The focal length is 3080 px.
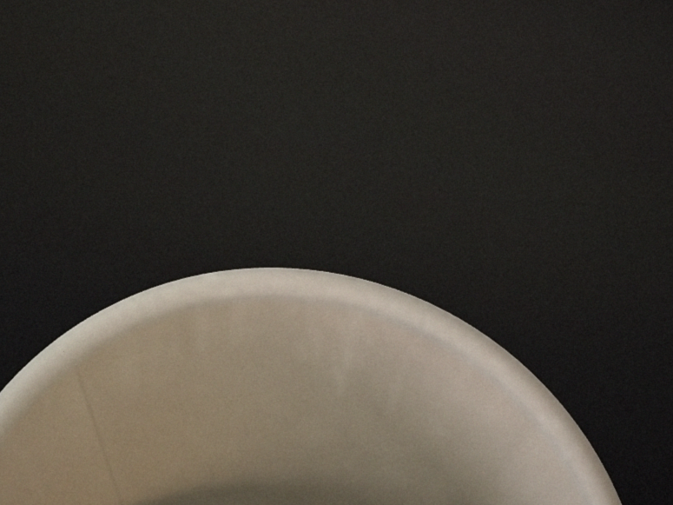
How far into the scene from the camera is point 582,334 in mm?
496

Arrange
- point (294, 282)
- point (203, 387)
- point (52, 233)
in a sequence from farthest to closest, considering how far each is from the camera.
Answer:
1. point (52, 233)
2. point (203, 387)
3. point (294, 282)

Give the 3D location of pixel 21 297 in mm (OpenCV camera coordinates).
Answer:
(-50, 7, 492)

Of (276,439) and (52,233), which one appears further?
(52,233)

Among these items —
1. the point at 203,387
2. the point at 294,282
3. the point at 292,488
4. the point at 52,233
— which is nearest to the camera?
the point at 294,282

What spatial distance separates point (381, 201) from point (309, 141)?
0.050 ft

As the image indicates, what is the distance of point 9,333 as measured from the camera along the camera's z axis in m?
0.490

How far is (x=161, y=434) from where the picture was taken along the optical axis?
1.371 ft

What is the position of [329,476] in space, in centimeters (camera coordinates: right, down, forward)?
(-0.1, 3.2, 44.4)

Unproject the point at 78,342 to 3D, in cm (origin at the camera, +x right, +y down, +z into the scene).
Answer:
(-3.1, 1.1, 37.4)

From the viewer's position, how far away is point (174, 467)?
43.4cm

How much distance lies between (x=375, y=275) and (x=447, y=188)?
0.062ft

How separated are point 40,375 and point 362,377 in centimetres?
4.8

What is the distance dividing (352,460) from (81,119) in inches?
3.72

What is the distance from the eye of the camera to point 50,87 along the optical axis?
1.644 feet

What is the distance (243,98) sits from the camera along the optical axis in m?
0.503

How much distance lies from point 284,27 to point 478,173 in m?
0.040

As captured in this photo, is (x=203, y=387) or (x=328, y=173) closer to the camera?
(x=203, y=387)

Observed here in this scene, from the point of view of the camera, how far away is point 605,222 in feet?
1.644

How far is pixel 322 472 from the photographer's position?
44.3 cm

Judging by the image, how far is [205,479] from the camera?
0.445m

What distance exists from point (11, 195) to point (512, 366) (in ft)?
0.471

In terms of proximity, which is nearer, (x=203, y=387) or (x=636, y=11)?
(x=203, y=387)
